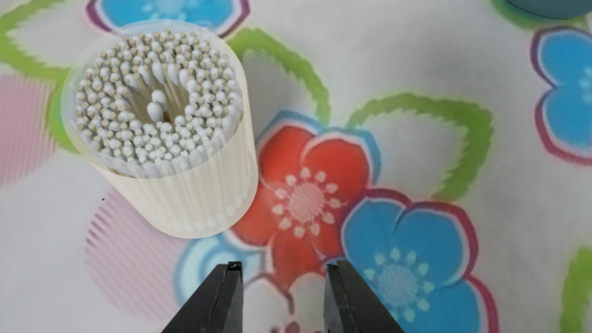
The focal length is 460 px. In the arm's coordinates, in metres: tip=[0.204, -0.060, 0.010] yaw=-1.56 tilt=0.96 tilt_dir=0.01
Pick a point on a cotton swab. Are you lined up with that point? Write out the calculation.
Cotton swab: pixel (154, 108)
Spot straight below the gripper: (282, 320)
Offset right in the picture ≈ -0.038 m
Offset up in the picture ≈ 0.052 m
Picture right, in the arm's axes = (cos(yaw), sin(yaw)) = (cos(-1.56), sin(-1.56)) = (0.011, -1.000)
Picture up, in the arm's axes = (-sin(yaw), cos(yaw)) = (1.000, 0.011)
Move = offset right · picture right + offset up · picture up = -0.038 · (0.011, -1.000) + 0.052 · (1.000, 0.011) = (0.052, 0.039) m
Target = tip + move = (0.204, -0.060) + (0.052, 0.039) = (0.256, -0.021) m
Distance to move = √(0.052² + 0.039²) = 0.065 m
Lined up (within 0.02 m)? 0.065 ≥ 0.02, so no
